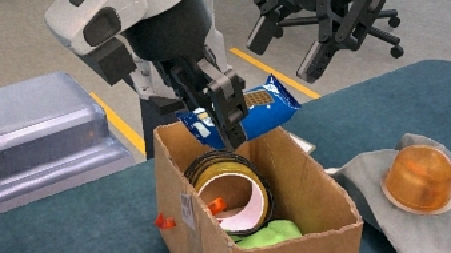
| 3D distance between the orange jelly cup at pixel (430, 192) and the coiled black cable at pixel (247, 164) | 20.9 cm. |
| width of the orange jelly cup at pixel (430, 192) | 8.6 cm. |
